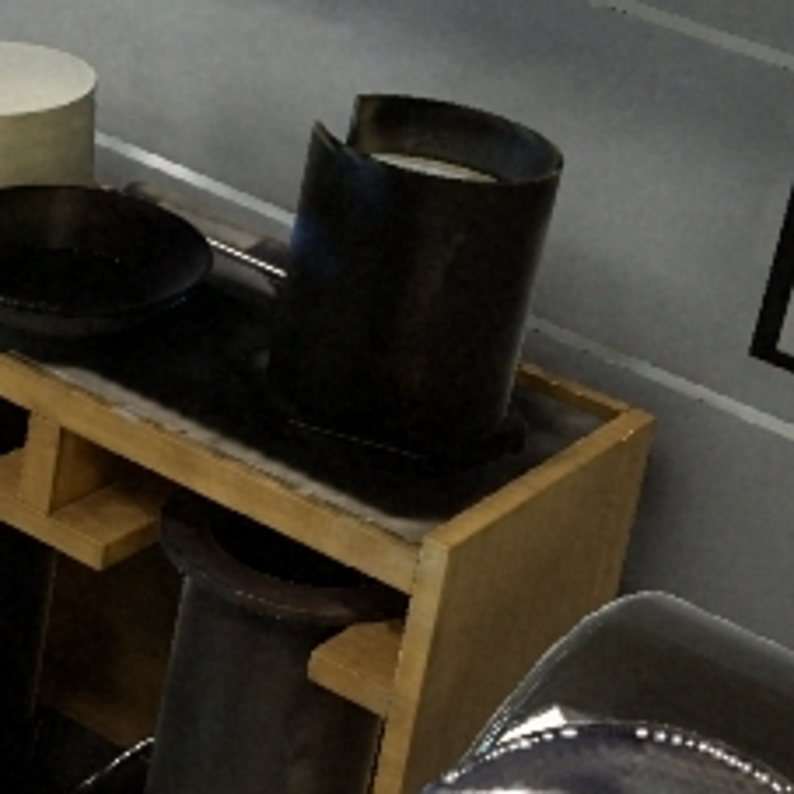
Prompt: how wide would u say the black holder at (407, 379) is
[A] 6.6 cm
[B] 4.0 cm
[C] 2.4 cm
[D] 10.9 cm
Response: [A] 6.6 cm

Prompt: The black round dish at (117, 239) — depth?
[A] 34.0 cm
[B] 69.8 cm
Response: [B] 69.8 cm

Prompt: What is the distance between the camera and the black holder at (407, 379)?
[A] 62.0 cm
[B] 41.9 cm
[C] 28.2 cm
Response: [A] 62.0 cm

